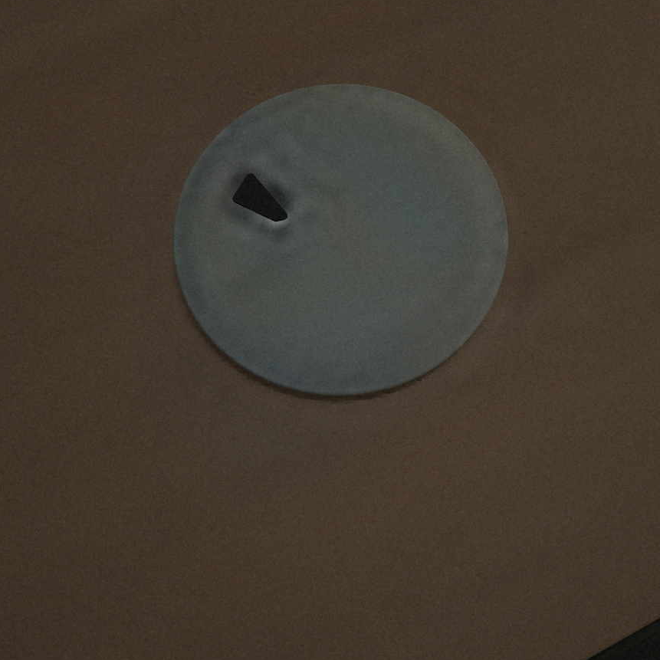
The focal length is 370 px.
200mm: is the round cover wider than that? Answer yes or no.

No.

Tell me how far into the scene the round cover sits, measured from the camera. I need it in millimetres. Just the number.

83

